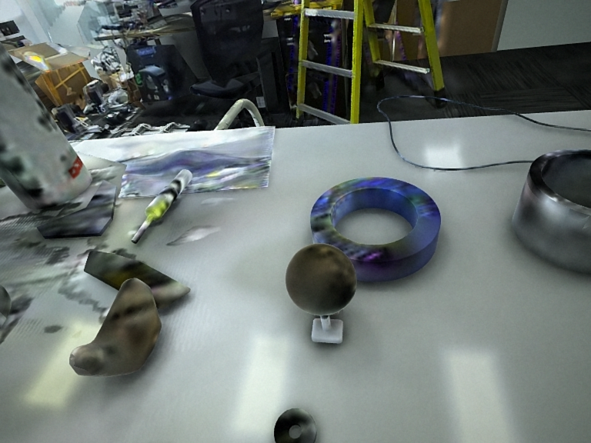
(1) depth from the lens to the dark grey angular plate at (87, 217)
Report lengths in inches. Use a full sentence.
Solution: The estimated depth of the dark grey angular plate at (87, 217) from the camera is 15.9in.
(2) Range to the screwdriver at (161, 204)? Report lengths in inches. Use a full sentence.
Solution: The distance between the camera and the screwdriver at (161, 204) comes out to 15.1in.
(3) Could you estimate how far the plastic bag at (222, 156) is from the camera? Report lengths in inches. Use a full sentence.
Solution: The camera is separated from the plastic bag at (222, 156) by 18.2in.
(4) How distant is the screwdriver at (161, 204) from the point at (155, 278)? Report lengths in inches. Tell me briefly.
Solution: Straight-line distance, the point at (155, 278) to the screwdriver at (161, 204): 4.0in.
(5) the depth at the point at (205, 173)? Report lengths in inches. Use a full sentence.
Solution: Relative to the camera, the point at (205, 173) sits at a depth of 17.5in.
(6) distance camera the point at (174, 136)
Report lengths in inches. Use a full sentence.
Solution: The image puts the point at (174, 136) at a depth of 21.2in.
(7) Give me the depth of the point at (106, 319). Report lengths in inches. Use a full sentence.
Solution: The camera is separated from the point at (106, 319) by 9.7in.
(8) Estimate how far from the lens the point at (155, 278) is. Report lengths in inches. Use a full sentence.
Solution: The point at (155, 278) has a depth from the camera of 12.3in.
